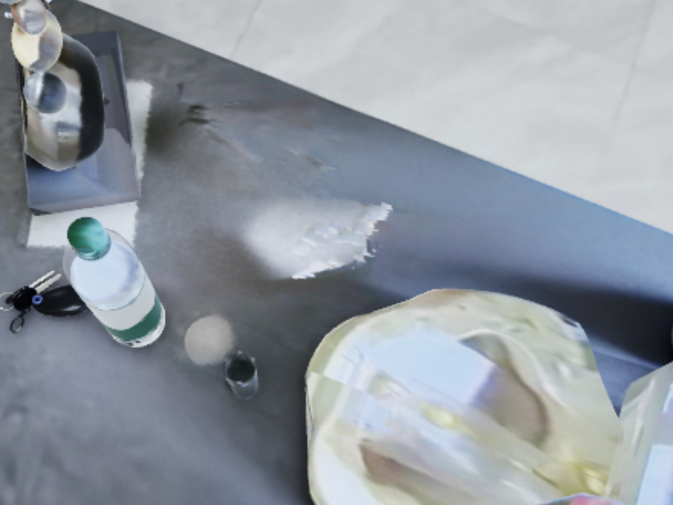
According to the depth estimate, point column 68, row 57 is seventy-seven centimetres from the camera.
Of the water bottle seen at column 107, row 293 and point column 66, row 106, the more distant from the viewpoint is point column 66, row 106.
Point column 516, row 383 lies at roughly seventy centimetres from the camera.
